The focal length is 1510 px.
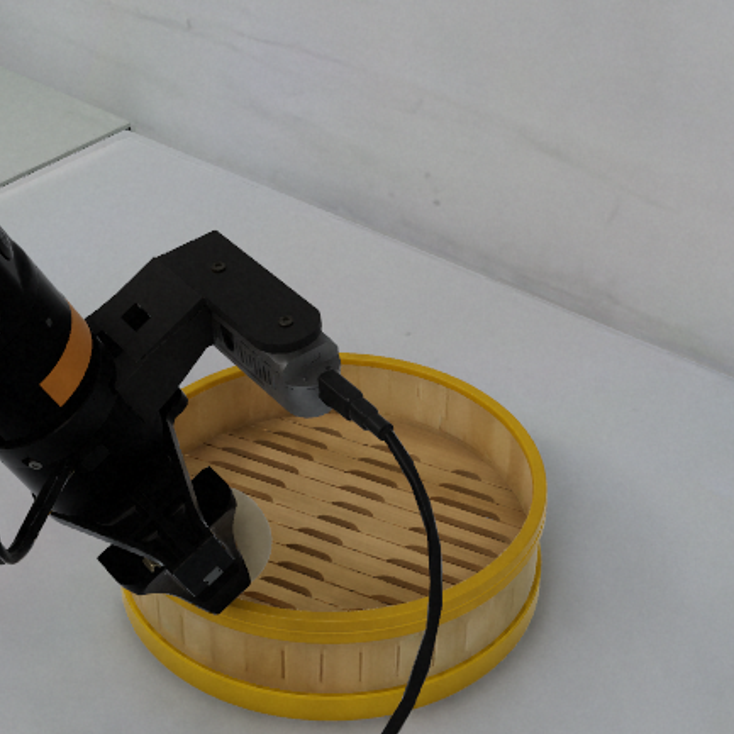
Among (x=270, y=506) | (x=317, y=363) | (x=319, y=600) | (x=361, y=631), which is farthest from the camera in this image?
(x=270, y=506)

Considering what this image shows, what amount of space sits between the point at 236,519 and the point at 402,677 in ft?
0.374

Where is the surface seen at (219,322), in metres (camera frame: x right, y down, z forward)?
(-0.054, -0.016, 0.551)

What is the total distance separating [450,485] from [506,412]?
1.94 inches

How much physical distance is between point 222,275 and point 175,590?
5.03 inches

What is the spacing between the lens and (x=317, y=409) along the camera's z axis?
534 millimetres

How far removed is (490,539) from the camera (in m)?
0.750

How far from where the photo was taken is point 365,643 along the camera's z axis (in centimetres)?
65.7

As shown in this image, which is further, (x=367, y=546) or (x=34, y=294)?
(x=367, y=546)

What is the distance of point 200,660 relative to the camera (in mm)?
685

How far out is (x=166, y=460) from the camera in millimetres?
565

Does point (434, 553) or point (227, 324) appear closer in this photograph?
point (434, 553)

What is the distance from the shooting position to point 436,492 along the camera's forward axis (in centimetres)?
78.0

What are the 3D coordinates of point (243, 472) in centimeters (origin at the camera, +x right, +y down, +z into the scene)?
(-6.6, 5.6, 79.6)

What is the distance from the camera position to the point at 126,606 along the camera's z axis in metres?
0.728

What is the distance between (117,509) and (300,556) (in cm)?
19.3

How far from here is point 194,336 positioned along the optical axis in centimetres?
55.3

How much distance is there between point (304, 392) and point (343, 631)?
0.531 feet

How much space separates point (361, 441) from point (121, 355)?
283 mm

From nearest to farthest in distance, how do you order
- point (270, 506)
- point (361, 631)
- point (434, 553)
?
point (434, 553), point (361, 631), point (270, 506)

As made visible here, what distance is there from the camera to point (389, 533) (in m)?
0.752

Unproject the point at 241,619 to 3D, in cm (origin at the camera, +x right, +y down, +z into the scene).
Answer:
(-5.5, 11.0, 65.3)

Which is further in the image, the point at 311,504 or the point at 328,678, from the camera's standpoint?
the point at 311,504
